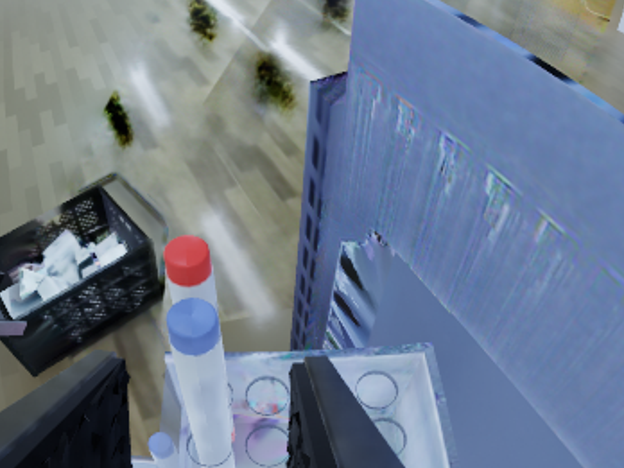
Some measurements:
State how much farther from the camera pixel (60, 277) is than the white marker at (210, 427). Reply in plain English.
Pixel (60, 277) is 1.3m farther back.
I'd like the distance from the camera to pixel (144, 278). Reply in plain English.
1.5m or so.
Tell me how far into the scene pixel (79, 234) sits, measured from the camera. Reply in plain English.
It's about 1.6m away.
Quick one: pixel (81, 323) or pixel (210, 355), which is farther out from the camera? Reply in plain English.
Probably pixel (81, 323).
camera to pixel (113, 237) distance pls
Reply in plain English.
Looks like 1.6m.
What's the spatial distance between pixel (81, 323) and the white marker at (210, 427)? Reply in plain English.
They're about 1.5m apart.
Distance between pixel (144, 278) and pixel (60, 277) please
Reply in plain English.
It comes to 0.3m.
